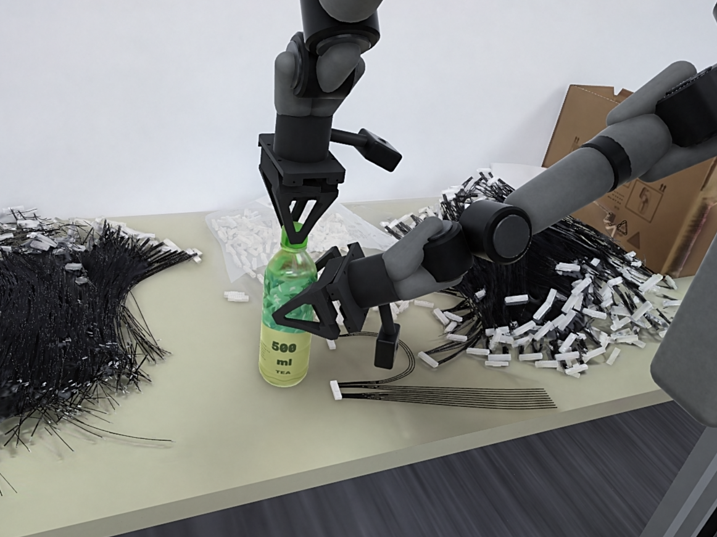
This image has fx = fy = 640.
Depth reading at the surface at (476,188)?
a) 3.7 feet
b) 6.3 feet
a) 3.7 feet

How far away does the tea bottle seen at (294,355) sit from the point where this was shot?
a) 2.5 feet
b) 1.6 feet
a) 2.5 feet

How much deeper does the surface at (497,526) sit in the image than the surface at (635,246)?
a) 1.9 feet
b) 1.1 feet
b) 1.1 feet

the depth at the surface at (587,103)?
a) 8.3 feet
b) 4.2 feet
b) 4.2 feet

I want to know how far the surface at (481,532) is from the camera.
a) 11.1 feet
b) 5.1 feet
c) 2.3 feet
b) 5.1 feet

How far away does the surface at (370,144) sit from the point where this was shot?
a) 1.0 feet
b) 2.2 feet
b) 2.2 feet

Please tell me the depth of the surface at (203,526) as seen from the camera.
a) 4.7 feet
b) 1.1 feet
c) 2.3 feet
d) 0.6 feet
a) 4.7 feet

